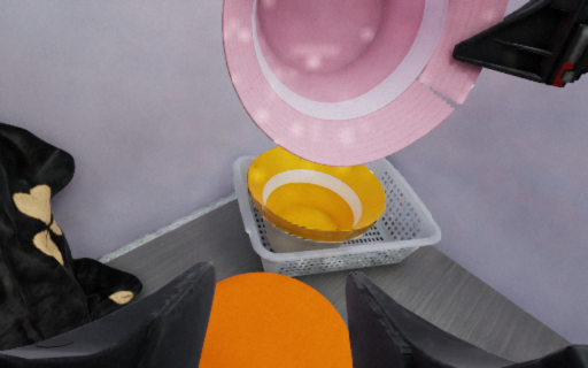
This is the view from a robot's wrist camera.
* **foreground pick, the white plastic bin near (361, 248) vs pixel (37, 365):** Pixel (37, 365).
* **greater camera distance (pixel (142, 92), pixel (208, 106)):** Pixel (208, 106).
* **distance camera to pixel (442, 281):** 729 millimeters.
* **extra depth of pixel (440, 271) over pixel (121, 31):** 271 millimeters.
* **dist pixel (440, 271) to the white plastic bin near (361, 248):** 239 millimeters.
